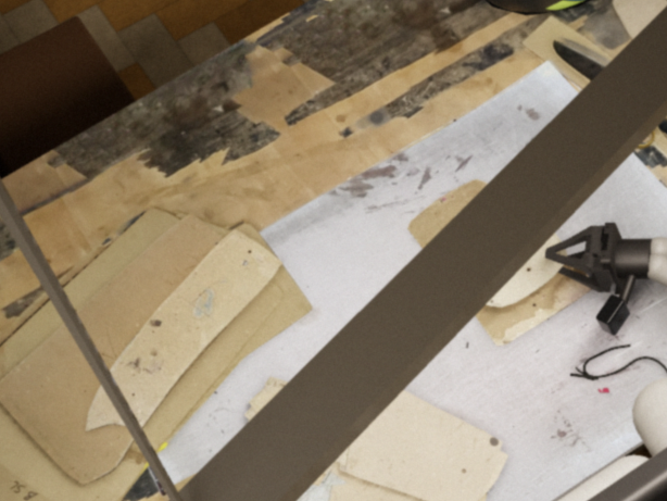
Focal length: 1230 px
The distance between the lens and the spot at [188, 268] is 1.84 m.
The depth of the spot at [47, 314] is 1.82 m.
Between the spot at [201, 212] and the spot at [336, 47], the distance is 0.37 m.
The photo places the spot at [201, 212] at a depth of 1.90 m.
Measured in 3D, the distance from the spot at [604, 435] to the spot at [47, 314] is 0.82 m.
